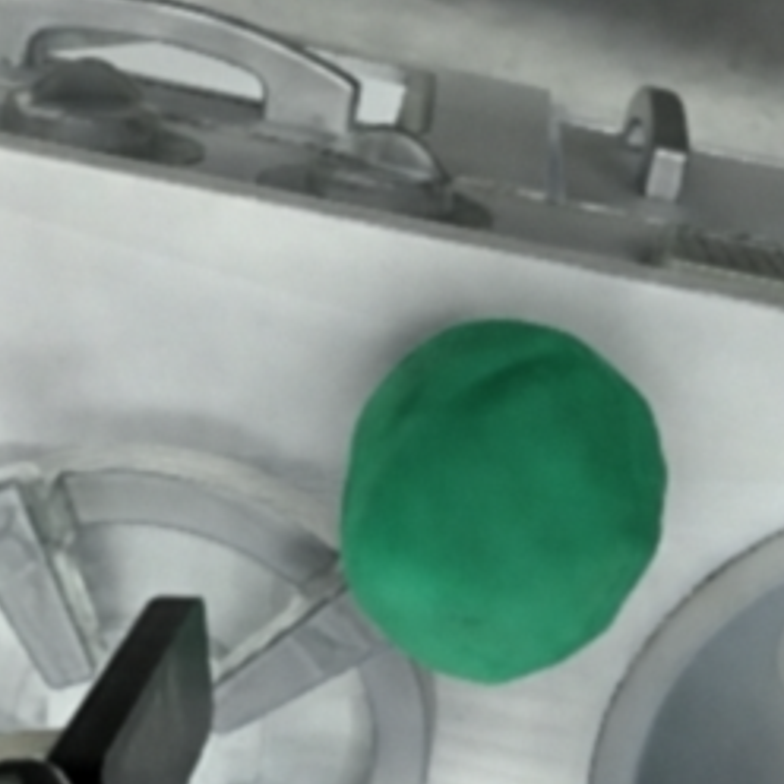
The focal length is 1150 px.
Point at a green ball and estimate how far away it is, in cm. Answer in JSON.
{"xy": [529, 488], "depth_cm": 19.3}
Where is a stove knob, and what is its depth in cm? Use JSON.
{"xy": [83, 90], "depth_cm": 28.2}
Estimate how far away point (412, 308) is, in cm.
24.8
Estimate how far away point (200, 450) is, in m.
0.26
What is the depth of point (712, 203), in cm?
38.0
